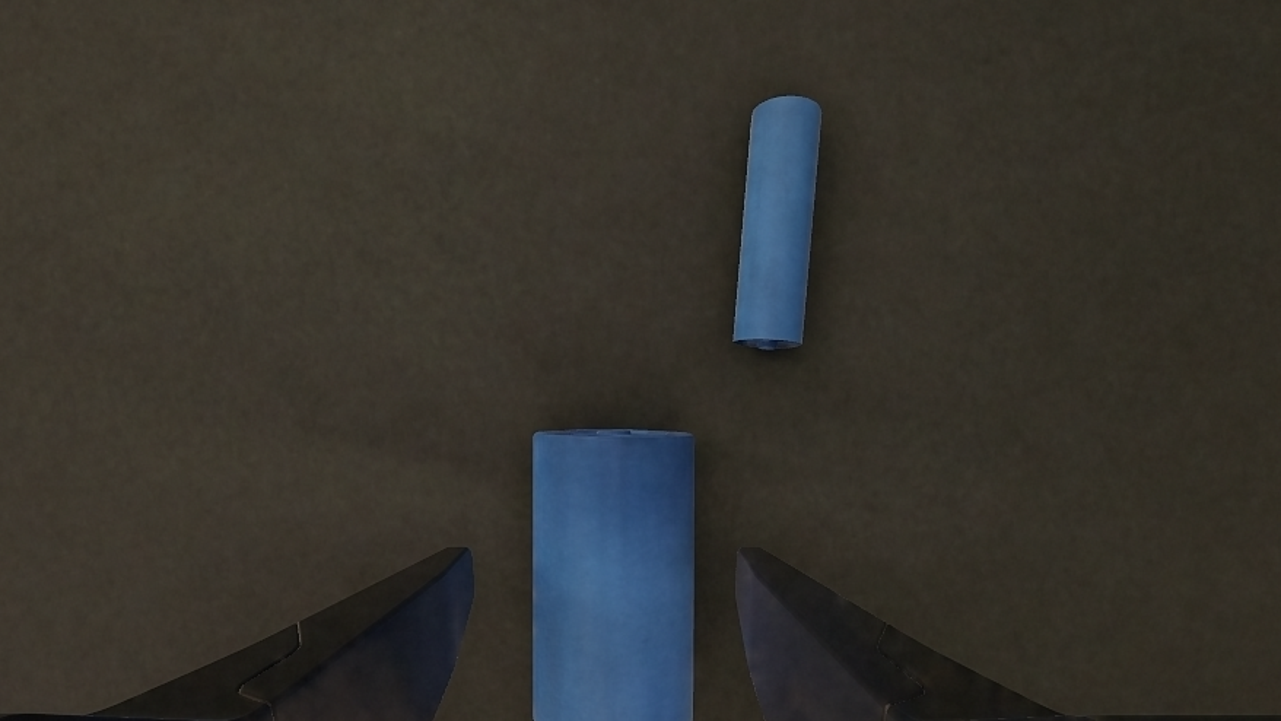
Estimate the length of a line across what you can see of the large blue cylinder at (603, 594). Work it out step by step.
True size ~ 3.1 cm
Edge pixels: (532, 594), (694, 594)
Size in pixels = 694 - 532 = 162 px
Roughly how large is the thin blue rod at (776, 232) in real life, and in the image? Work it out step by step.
True size ~ 5.1 cm
Edge pixels: (767, 348), (788, 96)
Size in pixels = sqrt((788 - 767)**2 + (348 - 96)**2) = 253 px
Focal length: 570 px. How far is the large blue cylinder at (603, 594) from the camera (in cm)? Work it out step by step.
Distance = focal length * true size / size in pixels = 570 * 3.1 / 162 = 10.9 cm
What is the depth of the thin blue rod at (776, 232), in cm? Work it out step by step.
Distance = focal length * true size / size in pixels = 570 * 5.1 / 253 = 11.5 cm
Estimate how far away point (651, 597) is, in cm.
10.2
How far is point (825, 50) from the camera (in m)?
0.129
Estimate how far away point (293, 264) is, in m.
0.130
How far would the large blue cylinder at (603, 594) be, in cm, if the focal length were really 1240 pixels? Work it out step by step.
Distance = focal length * true size / size in pixels = 1240 * 3.1 / 162 = 23.7 cm
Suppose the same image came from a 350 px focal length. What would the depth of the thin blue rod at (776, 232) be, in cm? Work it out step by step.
Distance = focal length * true size / size in pixels = 350 * 5.1 / 253 = 7.1 cm
